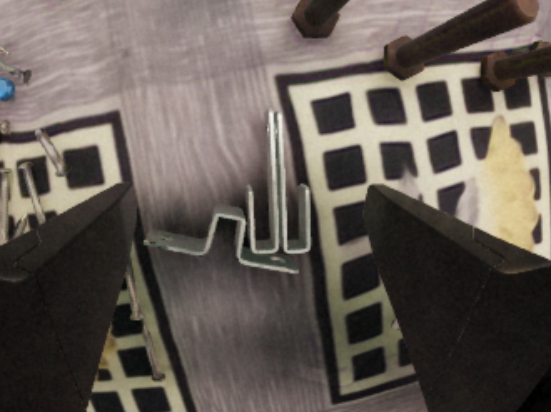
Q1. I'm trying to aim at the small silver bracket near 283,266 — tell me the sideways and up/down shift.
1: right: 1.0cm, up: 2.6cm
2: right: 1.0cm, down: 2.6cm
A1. 2

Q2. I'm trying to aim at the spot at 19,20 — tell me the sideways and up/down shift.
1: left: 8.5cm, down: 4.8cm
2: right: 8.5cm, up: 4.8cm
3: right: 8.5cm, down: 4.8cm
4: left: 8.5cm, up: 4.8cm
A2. 4

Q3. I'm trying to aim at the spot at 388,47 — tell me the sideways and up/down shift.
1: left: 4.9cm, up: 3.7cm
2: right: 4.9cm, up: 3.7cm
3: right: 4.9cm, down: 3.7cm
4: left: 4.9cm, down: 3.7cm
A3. 2

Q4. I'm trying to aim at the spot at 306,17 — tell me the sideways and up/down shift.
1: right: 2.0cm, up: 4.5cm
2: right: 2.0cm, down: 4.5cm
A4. 1

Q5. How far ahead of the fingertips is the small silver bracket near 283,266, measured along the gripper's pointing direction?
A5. 0.6cm.

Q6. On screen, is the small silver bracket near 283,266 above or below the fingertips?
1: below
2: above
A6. 1

